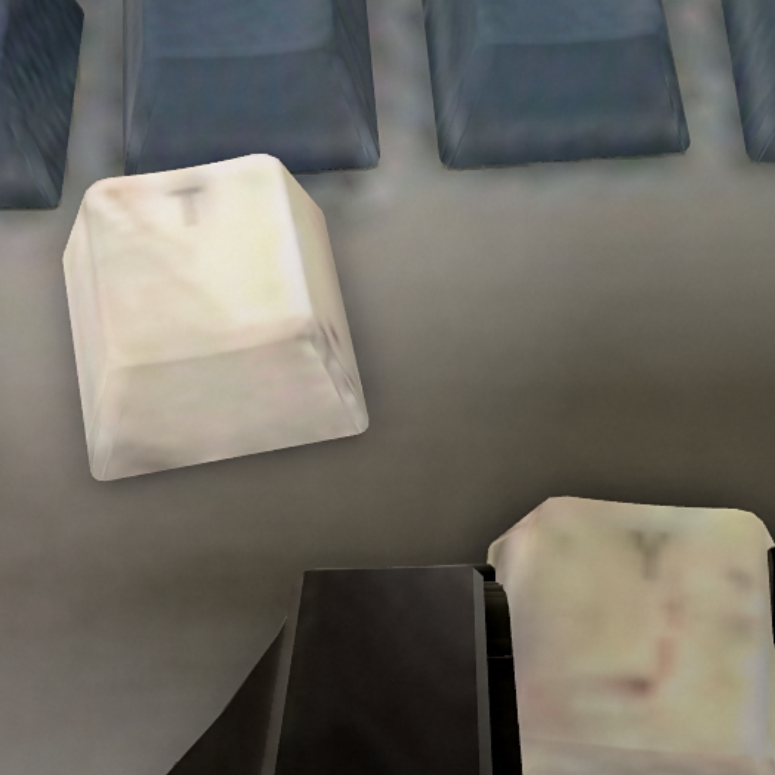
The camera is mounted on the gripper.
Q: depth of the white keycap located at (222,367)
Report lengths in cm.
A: The estimated depth of the white keycap located at (222,367) from the camera is 11.2 cm.
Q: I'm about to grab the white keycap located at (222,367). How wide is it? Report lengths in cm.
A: Measured across, the white keycap located at (222,367) comes to 1.8 cm.
